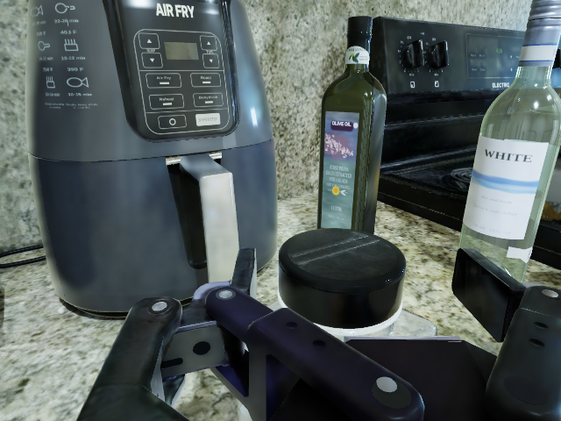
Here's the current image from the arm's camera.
Question: Is the point at [84, 378] beyond where the jaws end up after a 20 cm advance along their pointing direction? True or false?
Answer: false

Question: On which side, left or right, of the fingers is the clear bottle at [500, 162]?
Answer: right

Question: The air fryer at [189, 67] — left of the gripper or not? True or false?
Answer: true

Question: Point the gripper at the air fryer at [189, 67]: going by the camera picture, up or down?
Answer: up

